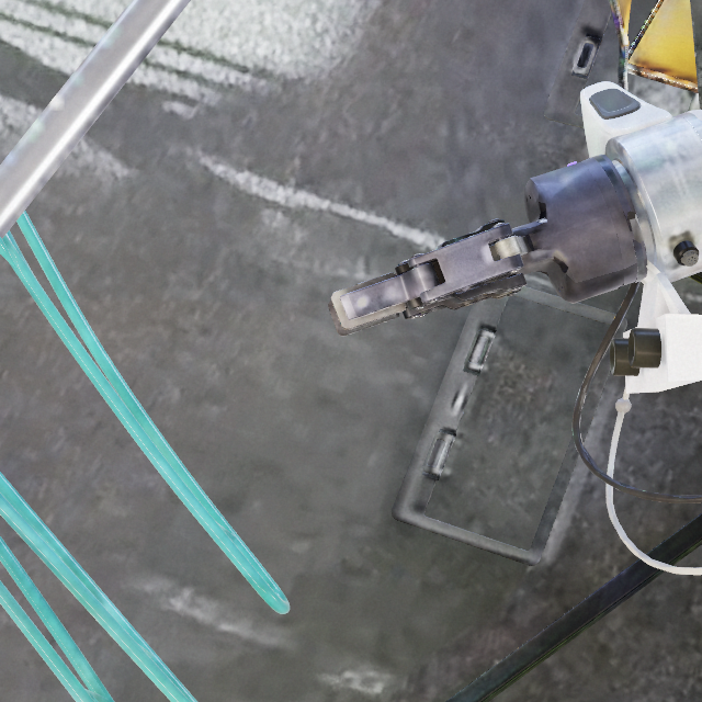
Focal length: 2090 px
Question: Order the clothes rack at column 32, row 166 and point column 539, row 302 by distance to the camera: which is closest?
Answer: the clothes rack at column 32, row 166

Question: How far off is point column 536, row 211 from whoever took this picture?
Answer: 115.9 cm

Question: Compute the depth of the green coat hanger at column 135, row 423 in camera coordinates.
Answer: 117.7 cm

Question: When you look at this photo, can you tell me which of the two, point column 629, row 132 or point column 701, row 543, is positioned farther away from the camera that took it?
Answer: point column 701, row 543

